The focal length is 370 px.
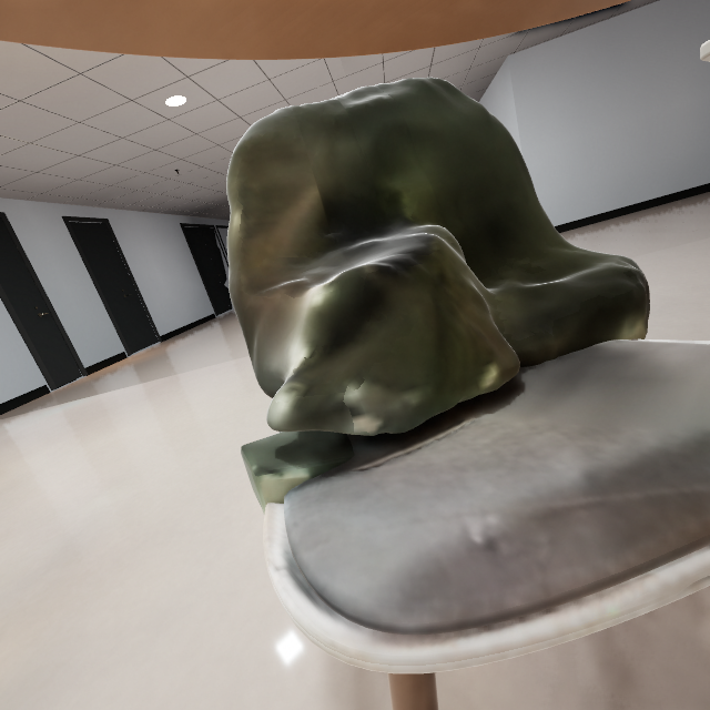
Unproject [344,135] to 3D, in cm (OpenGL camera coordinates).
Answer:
(-1.4, 29.2, -49.3)

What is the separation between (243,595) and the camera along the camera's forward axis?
32.77 inches

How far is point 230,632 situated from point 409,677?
646 mm

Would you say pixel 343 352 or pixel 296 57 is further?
pixel 343 352

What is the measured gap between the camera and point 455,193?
499 millimetres

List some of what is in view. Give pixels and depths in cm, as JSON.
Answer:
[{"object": "dark green jacket", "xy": [379, 223], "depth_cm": 47.8}]

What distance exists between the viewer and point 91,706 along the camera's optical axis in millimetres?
688

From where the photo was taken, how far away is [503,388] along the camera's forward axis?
38.2cm

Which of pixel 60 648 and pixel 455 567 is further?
pixel 60 648

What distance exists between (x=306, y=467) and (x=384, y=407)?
0.264ft

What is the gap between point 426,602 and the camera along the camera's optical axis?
7.31 inches

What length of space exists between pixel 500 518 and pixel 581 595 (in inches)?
1.98

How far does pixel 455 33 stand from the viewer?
0.191 meters

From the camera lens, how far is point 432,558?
20.5 cm

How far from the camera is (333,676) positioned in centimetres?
62.0

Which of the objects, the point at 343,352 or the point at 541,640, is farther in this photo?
the point at 343,352

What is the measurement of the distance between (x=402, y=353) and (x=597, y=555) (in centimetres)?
18.2

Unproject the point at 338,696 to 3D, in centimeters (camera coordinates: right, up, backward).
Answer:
(-2.6, -54.4, -58.9)
